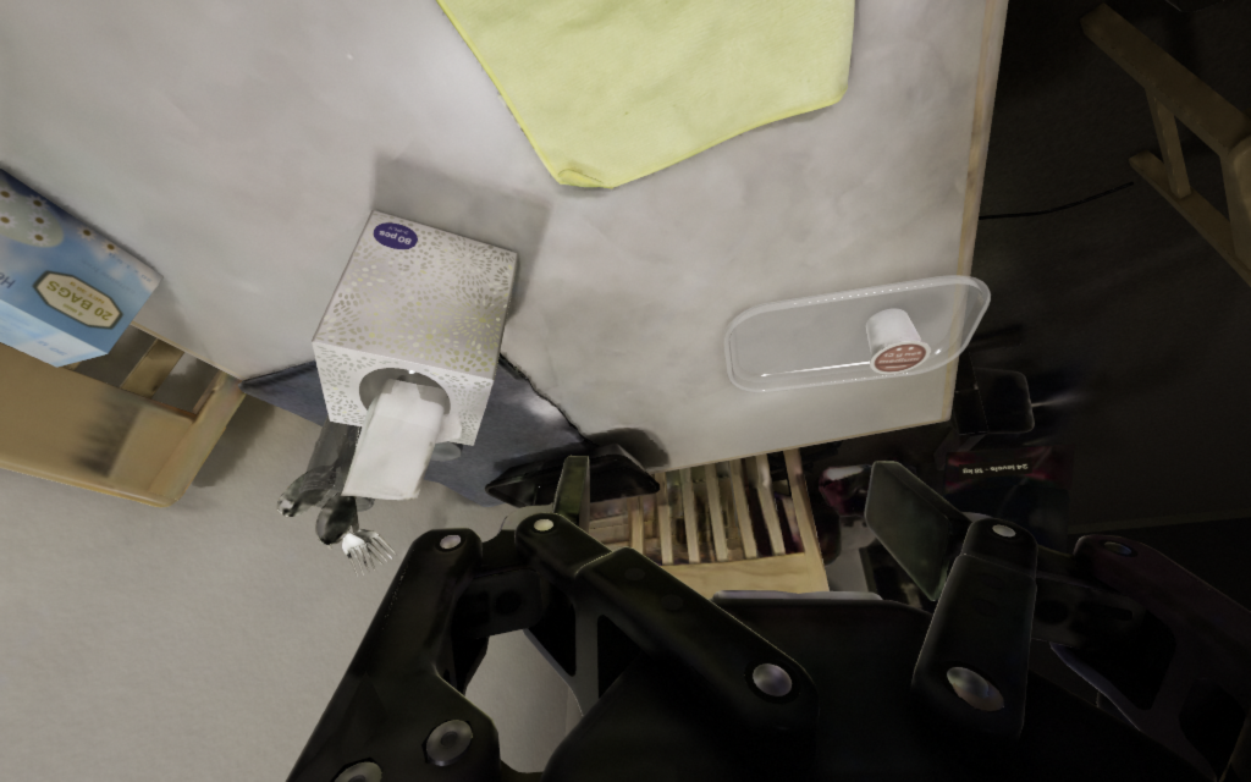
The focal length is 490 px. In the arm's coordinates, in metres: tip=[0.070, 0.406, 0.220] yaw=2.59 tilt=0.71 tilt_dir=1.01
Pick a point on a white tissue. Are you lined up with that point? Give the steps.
White tissue: pixel (408, 435)
Going straight down, the gripper lands at: (682, 93)
Offset right in the image ≈ -0.186 m
Offset up in the image ≈ -0.158 m
Image right, in the arm's axes = (cos(yaw), sin(yaw)) = (cos(2.59), sin(2.59)) = (-0.852, 0.524)
Image up, in the arm's axes = (-sin(yaw), cos(yaw)) = (-0.524, -0.852)
Move = offset right * image right + offset up * image up = -0.186 * (-0.852, 0.524) + (-0.158) * (-0.524, -0.852) = (0.241, 0.037) m
Goal = tip + move = (0.070, 0.406) + (0.241, 0.037) = (0.311, 0.443) m
Distance to move = sqrt(0.241^2 + 0.037^2) = 0.244 m
Lined up (within 0.02 m)? 0.244 >= 0.02, so no
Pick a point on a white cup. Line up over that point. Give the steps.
White cup: pixel (897, 348)
Going straight down, the gripper lands at: (682, 93)
Offset right in the image ≈ 0.207 m
Offset up in the image ≈ -0.194 m
Image right, in the arm's axes = (cos(yaw), sin(yaw)) = (cos(2.59), sin(2.59)) = (-0.852, 0.524)
Image up, in the arm's axes = (-sin(yaw), cos(yaw)) = (-0.524, -0.852)
Move = offset right * image right + offset up * image up = 0.207 * (-0.852, 0.524) + (-0.194) * (-0.524, -0.852) = (-0.075, 0.274) m
Goal = tip + move = (0.070, 0.406) + (-0.075, 0.274) = (-0.005, 0.680) m
Distance to move = sqrt((-0.075)^2 + 0.274^2) = 0.284 m
Already lined up (within 0.02 m)? 0.284 >= 0.02, so no
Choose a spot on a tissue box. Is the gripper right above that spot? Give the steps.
Tissue box: pixel (411, 310)
Going straight down, the gripper lands at: (682, 93)
Offset right in the image ≈ -0.183 m
Offset up in the image ≈ -0.107 m
Image right, in the arm's axes = (cos(yaw), sin(yaw)) = (cos(2.59), sin(2.59)) = (-0.852, 0.524)
Image up, in the arm's axes = (-sin(yaw), cos(yaw)) = (-0.524, -0.852)
Move = offset right * image right + offset up * image up = -0.183 * (-0.852, 0.524) + (-0.107) * (-0.524, -0.852) = (0.212, -0.005) m
Goal = tip + move = (0.070, 0.406) + (0.212, -0.005) = (0.282, 0.401) m
Distance to move = sqrt(0.212^2 + (-0.005)^2) = 0.212 m
Lined up (within 0.02 m)? 0.212 >= 0.02, so no
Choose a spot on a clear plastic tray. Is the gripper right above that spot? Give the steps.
Clear plastic tray: pixel (783, 335)
Going straight down, the gripper lands at: (682, 93)
Offset right in the image ≈ 0.125 m
Offset up in the image ≈ -0.234 m
Image right, in the arm's axes = (cos(yaw), sin(yaw)) = (cos(2.59), sin(2.59)) = (-0.852, 0.524)
Image up, in the arm's axes = (-sin(yaw), cos(yaw)) = (-0.524, -0.852)
Move = offset right * image right + offset up * image up = 0.125 * (-0.852, 0.524) + (-0.234) * (-0.524, -0.852) = (0.016, 0.265) m
Goal = tip + move = (0.070, 0.406) + (0.016, 0.265) = (0.086, 0.671) m
Distance to move = sqrt(0.016^2 + 0.265^2) = 0.265 m
Lined up (within 0.02 m)? 0.265 >= 0.02, so no
